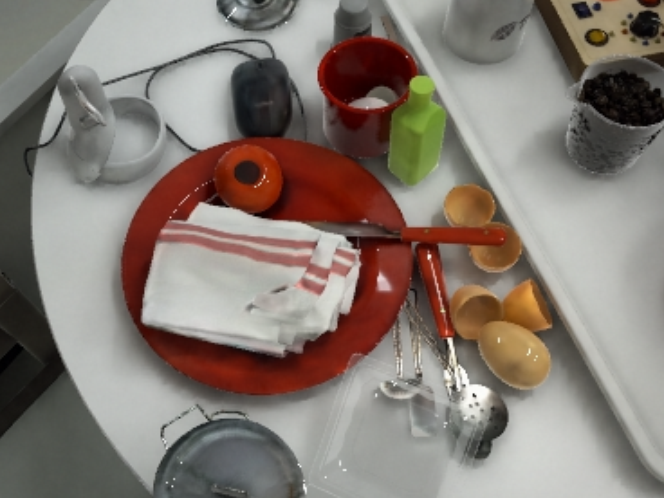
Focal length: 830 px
Q1. Tell me how far into the scene the white controller near x=87, y=152 sits, measured from the camera.
A. 769 millimetres B. 3263 millimetres C. 1584 millimetres
A1. A

Q2. what depth is the red toy tomato near x=253, y=166 at
A. 406 millimetres B. 746 millimetres
A2. B

Q3. Is the surface at x=406, y=197 farther from the camera than the surface at x=20, y=190?
A. Yes B. No
A3. B

